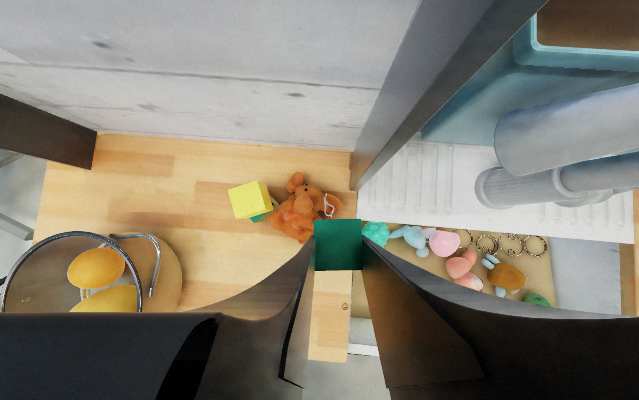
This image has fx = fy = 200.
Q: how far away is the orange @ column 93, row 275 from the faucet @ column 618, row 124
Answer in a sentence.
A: The segment joining the faucet @ column 618, row 124 and the orange @ column 93, row 275 has a length of 38.4 centimeters.
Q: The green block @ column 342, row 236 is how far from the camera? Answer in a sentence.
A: Looking through the camera, the green block @ column 342, row 236 is about 11.6 centimeters away.
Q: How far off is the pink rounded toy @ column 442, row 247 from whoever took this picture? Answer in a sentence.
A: The distance between the lens and the pink rounded toy @ column 442, row 247 is 29.6 centimeters.
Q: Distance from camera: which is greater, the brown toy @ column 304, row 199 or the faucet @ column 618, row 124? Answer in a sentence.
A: For the brown toy @ column 304, row 199 versus the faucet @ column 618, row 124, the deeper object is the brown toy.
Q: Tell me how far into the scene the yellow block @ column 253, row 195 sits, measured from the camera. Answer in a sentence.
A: The camera is separated from the yellow block @ column 253, row 195 by 18.5 centimeters.
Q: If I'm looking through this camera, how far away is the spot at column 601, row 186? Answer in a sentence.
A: The estimated depth of the spot at column 601, row 186 from the camera is 14.5 centimeters.
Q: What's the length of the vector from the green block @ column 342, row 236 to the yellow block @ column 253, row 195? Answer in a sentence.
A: Measured point to point, the green block @ column 342, row 236 and the yellow block @ column 253, row 195 are 10.5 centimeters apart.
